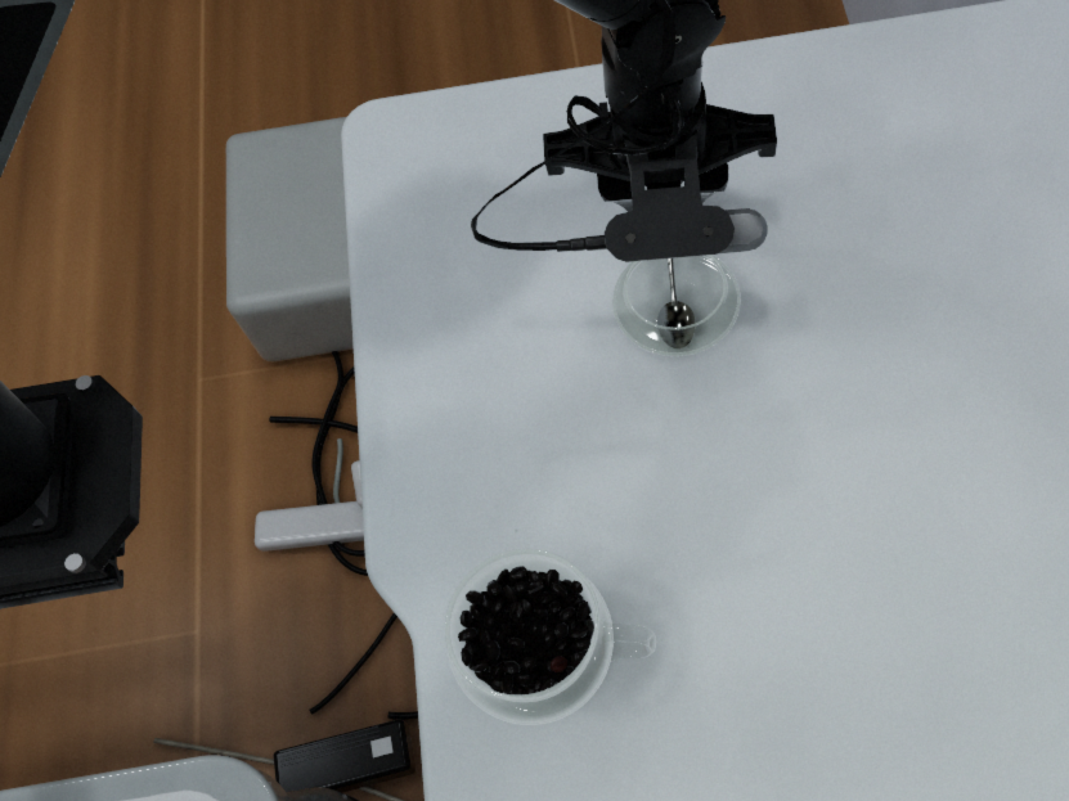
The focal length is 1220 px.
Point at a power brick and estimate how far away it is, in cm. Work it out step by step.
Position in the image: (383, 741)
Edges: (337, 735), (351, 790)
Size in the image = √((351 − 337)² + (790 − 735)²) = 57 px
Actual size ≈ 6.6 cm
Distance = focal length × actual size ÷ size in the image = 1220 × 6.6 ÷ 57 = 141.3 cm
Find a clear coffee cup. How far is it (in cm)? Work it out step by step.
Position in the image: (549, 706)
Edges: (461, 581), (594, 693)
Size in the image = √((594 − 461)² + (693 − 581)²) = 174 px
Actual size ≈ 10.0 cm
Distance = focal length × actual size ÷ size in the image = 1220 × 10.0 ÷ 174 = 70.1 cm
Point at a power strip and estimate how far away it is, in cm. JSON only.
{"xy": [315, 518], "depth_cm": 159.1}
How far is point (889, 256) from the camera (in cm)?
87.8
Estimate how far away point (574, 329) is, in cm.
86.3
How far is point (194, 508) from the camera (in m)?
1.64
